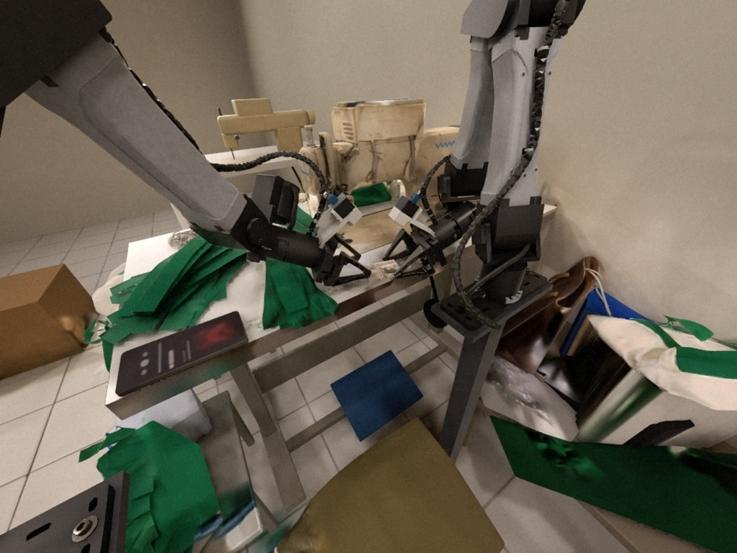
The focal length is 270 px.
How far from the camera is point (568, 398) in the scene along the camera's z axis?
0.692 m

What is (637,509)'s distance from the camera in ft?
1.791

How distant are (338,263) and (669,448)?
0.818 metres

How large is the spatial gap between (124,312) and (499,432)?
859 mm

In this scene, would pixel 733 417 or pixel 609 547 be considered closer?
pixel 733 417

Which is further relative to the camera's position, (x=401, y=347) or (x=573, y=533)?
(x=401, y=347)

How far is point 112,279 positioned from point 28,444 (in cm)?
74.8

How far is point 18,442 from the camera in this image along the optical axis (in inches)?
40.35

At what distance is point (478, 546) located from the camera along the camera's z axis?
0.472m

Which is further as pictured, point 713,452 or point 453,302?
point 713,452

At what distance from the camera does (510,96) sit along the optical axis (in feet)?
1.073

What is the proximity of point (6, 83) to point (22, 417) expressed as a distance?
170.1 centimetres

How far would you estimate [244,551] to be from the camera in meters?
0.758

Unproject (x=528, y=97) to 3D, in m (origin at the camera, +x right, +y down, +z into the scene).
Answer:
(0.192, -0.214, 0.321)

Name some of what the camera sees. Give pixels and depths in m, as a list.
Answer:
- phone [153, 368]: 0.366 m
- white bag [613, 354]: 0.578 m

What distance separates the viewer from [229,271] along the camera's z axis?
1.838 feet

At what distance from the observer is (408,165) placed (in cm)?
63.3

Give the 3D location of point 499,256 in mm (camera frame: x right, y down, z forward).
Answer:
(194, -29, 396)
